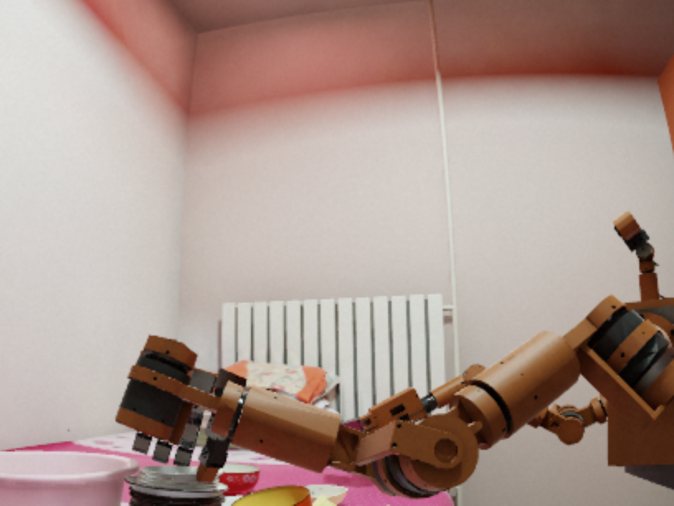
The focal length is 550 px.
How far away from the viewer does the pink plastic basin near (x=17, y=498) sit (m)? Just the number.
0.66
which is nearer, the spot at (x=61, y=280) or the orange bowl near (x=286, y=500)
orange bowl near (x=286, y=500)
between the spot at (x=81, y=177) and the spot at (x=220, y=319) which is further from camera
spot at (x=220, y=319)
Tell me whether the spot at (x=75, y=384) is closer to the camera than the spot at (x=256, y=225). Write 1 for yes and 0 for no.
1
